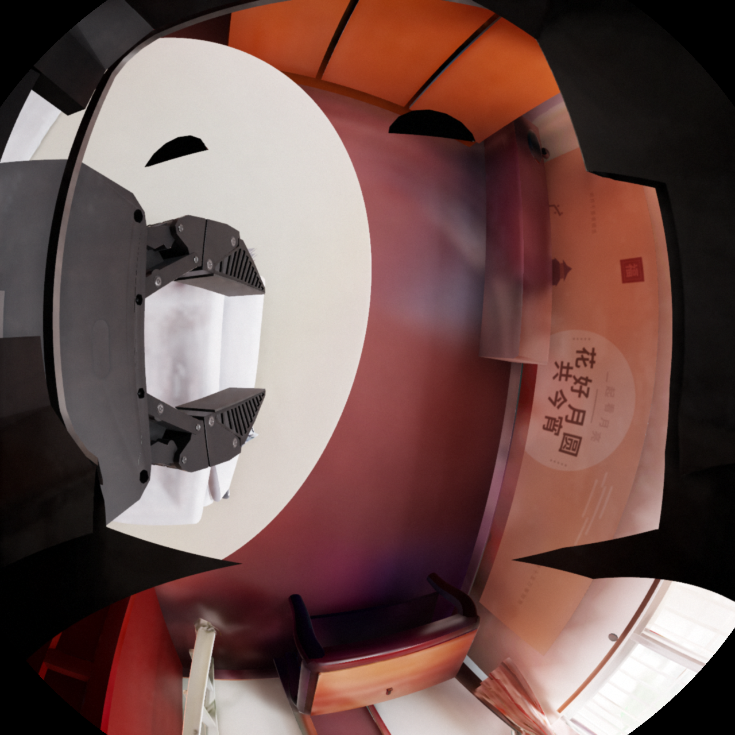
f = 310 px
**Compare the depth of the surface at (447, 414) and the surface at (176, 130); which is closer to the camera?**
The surface at (176, 130)

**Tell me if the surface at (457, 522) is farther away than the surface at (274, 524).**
Yes

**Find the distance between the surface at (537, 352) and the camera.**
About 45 inches

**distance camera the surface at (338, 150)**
About 13 inches

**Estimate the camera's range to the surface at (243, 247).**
About 6 inches

